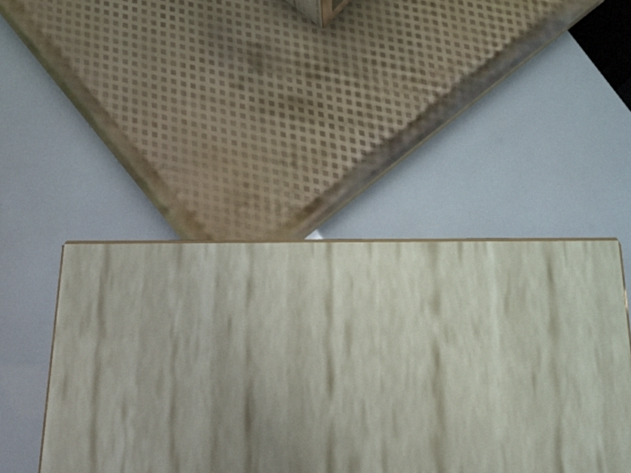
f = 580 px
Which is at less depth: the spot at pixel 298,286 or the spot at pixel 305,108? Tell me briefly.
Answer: The spot at pixel 298,286 is nearer the lens.
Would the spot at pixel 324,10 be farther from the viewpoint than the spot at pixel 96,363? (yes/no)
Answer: Yes.
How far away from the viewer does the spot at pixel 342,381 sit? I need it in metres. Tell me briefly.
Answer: Close to 0.082 m.
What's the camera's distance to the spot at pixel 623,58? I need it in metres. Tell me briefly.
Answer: Close to 0.603 m.
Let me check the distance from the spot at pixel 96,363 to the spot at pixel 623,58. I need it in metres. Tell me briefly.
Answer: Close to 0.668 m.
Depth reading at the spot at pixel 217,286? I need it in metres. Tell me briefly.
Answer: Roughly 0.086 m from the viewpoint.
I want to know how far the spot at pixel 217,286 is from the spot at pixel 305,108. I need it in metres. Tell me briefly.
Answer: It's about 0.224 m.
